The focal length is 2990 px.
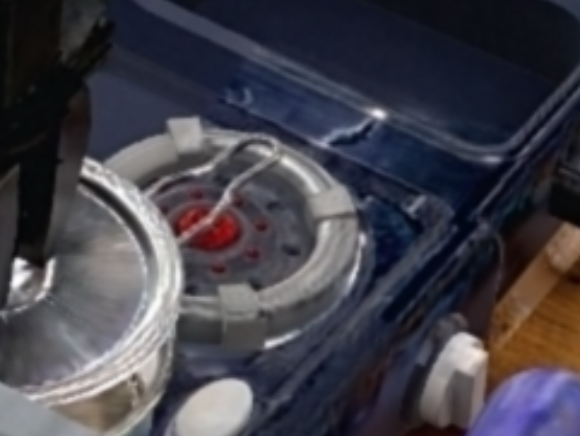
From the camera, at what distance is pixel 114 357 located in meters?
0.738

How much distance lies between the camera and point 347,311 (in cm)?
84.8

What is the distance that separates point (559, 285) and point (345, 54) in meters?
0.113

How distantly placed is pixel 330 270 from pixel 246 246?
27 mm

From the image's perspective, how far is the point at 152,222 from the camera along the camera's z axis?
774 millimetres

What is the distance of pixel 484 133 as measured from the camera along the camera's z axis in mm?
952

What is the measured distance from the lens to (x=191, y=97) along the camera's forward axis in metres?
0.909

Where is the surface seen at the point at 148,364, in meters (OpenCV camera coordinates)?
(-0.038, 0.039, 0.793)

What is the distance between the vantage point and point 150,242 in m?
0.770

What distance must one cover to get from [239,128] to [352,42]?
9.3 centimetres

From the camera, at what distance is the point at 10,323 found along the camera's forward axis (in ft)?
2.437

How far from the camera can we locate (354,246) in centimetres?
85.8

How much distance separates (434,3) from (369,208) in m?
0.125

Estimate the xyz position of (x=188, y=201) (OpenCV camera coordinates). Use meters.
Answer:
(-0.029, -0.005, 0.871)

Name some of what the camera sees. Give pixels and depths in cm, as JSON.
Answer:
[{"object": "stove knob", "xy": [463, 352], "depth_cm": 85.3}, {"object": "white stove button", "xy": [193, 432], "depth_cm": 80.2}]
